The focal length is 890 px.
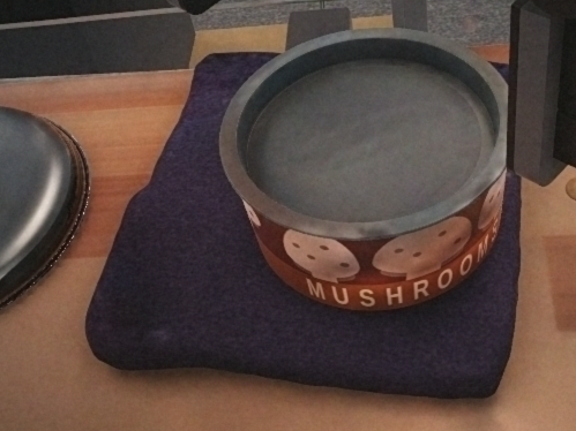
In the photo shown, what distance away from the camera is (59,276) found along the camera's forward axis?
0.785ft

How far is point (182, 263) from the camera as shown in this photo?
220 mm

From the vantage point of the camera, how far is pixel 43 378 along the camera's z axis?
218 mm

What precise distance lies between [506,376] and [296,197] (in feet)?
0.204

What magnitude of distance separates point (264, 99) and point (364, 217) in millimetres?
45

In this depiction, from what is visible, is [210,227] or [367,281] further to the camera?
[210,227]

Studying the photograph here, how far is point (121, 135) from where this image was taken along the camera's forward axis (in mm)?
273

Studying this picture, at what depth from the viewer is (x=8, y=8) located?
1.905ft

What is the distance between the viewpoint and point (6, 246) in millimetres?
236

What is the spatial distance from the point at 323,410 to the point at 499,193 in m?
0.063

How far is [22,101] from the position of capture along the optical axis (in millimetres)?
291

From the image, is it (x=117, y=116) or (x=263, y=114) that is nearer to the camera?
(x=263, y=114)

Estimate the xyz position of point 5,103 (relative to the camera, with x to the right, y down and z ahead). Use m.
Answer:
(-0.092, -0.037, 0.292)

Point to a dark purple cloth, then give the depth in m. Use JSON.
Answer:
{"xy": [191, 274], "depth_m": 0.218}

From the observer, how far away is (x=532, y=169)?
148 millimetres

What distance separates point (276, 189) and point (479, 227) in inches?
1.79

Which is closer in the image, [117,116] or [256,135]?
[256,135]

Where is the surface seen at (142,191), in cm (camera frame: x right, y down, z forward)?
(-3.9, -0.6, 23.9)
